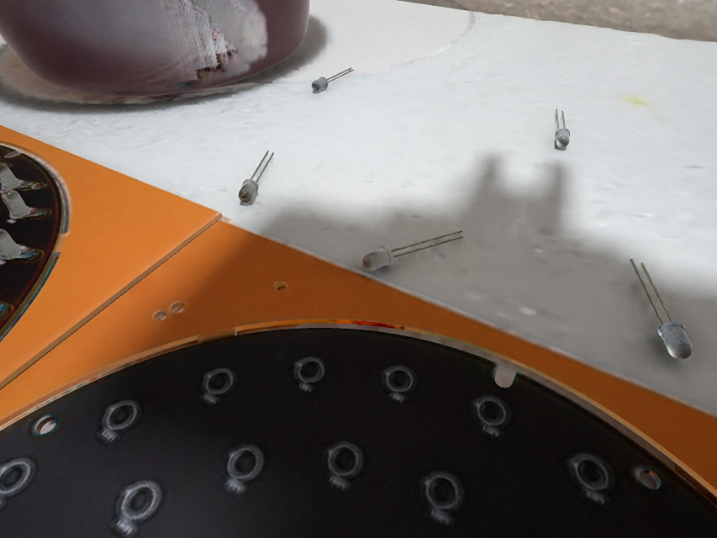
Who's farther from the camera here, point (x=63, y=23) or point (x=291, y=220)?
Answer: Point (x=63, y=23)
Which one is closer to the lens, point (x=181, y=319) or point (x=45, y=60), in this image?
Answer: Point (x=181, y=319)
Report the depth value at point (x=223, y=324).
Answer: About 11.5 cm
